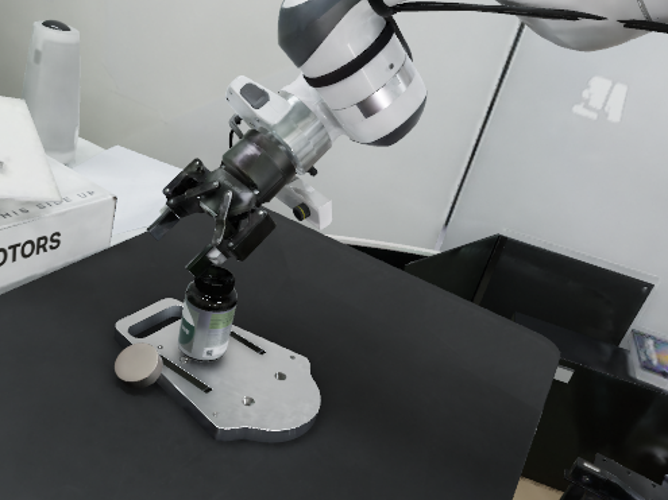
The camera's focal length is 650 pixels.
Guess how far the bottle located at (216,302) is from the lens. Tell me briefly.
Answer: Depth: 77.1 cm.
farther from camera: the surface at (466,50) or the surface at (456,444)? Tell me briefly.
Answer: Looks like the surface at (466,50).
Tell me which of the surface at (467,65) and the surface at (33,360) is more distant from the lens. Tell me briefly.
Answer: I'd go with the surface at (467,65).
